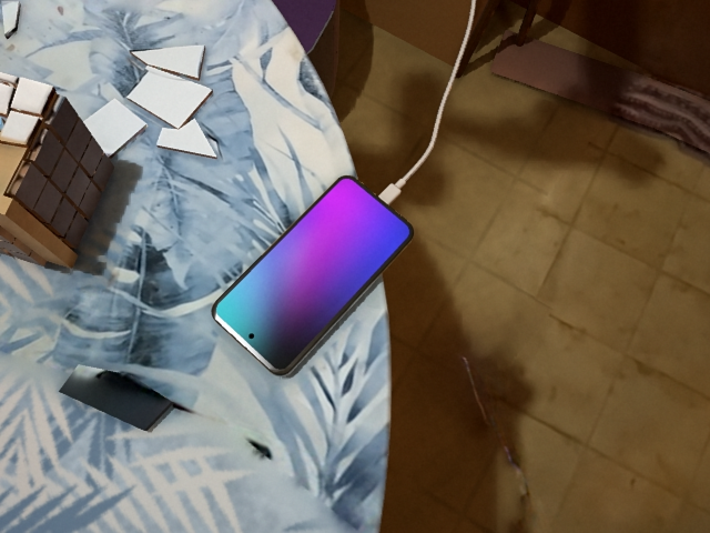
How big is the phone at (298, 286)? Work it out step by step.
True span ≈ 15.3 cm
Endpoints: (243, 347), (380, 198)
Apparent span = √((380 - 243)² + (347 - 198)²) = 202 px
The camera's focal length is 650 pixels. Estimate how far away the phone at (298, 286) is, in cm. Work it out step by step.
Distance from the camera = focal length · true span / apparent span = 650 · 15.3 / 202 = 49.2 cm
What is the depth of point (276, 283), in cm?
48.3
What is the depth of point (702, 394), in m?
1.218
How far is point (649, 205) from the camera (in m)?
1.331
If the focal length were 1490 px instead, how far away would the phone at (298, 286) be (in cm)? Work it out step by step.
Distance from the camera = focal length · true span / apparent span = 1490 · 15.3 / 202 = 112.9 cm
